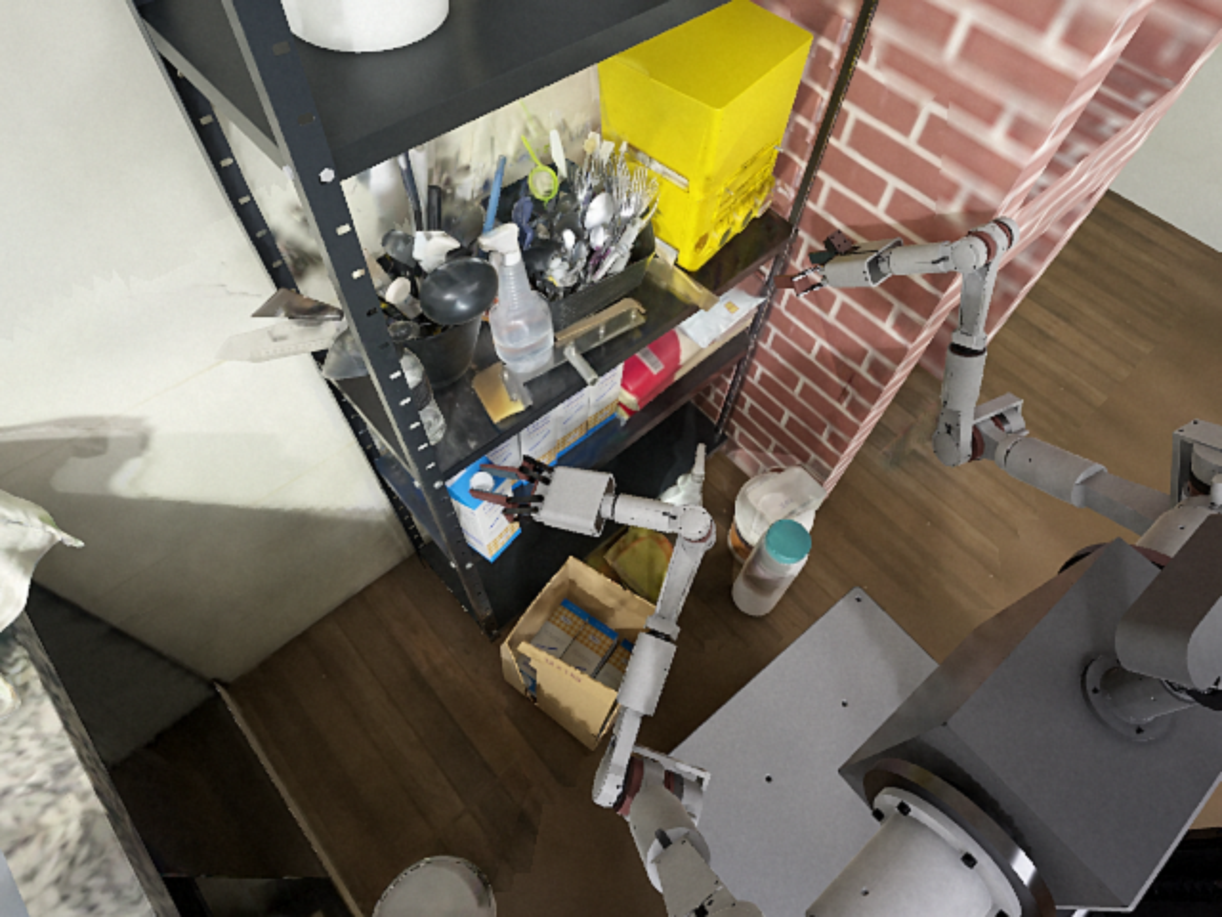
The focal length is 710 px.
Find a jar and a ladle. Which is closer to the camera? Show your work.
Jar: pixel (781, 551), depth ~ 143.7 cm
Ladle: pixel (470, 281), depth ~ 80.5 cm
Compare the depths: 80.5 < 143.7
Closer: ladle
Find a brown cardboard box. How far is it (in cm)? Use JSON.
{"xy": [573, 705], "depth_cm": 134.4}
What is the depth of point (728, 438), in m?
1.87
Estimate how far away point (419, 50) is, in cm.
61.3
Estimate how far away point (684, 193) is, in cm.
105.7
